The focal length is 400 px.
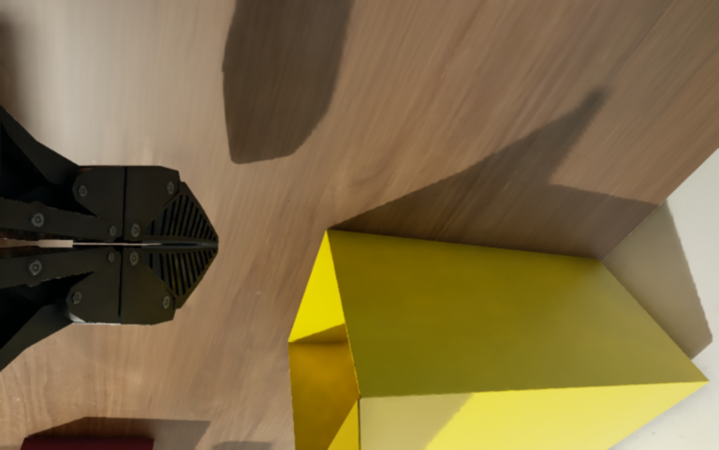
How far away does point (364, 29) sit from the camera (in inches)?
7.93

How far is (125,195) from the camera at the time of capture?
128mm

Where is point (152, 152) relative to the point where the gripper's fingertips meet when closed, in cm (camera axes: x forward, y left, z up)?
(1.9, 2.9, 5.0)

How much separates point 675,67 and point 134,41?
1.031 feet

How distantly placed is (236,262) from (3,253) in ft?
0.616

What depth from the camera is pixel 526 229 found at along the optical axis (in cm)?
32.7

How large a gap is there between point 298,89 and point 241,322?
0.200m

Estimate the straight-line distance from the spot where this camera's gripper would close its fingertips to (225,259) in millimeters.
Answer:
81

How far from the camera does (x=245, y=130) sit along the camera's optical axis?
223 millimetres

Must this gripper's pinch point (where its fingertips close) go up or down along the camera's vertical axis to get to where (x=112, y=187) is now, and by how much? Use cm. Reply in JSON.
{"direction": "up", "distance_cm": 2.1}

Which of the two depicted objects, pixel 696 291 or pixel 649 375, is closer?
pixel 649 375

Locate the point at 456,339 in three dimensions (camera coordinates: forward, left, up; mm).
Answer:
(237, -57, -68)

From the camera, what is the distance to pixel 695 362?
310 mm

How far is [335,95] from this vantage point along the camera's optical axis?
0.723ft

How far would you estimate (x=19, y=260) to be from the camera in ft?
0.292

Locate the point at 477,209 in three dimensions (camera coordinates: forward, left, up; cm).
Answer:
(30.1, -8.9, 1.2)

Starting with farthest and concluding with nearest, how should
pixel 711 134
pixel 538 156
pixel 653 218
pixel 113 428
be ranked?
pixel 113 428
pixel 653 218
pixel 711 134
pixel 538 156

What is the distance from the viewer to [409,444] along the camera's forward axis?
24.1 cm

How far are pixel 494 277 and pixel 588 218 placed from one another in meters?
0.108

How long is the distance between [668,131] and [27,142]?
0.364 m

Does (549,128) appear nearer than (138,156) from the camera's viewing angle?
No

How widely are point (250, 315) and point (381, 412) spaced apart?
0.158 metres

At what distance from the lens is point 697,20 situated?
0.778 feet

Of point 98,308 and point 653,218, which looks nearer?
point 98,308

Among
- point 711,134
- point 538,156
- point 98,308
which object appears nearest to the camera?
point 98,308

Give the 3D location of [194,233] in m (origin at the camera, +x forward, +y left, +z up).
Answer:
(0.178, 0.074, -0.004)

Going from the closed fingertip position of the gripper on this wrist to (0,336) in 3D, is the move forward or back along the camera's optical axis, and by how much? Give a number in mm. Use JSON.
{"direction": "back", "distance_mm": 108}
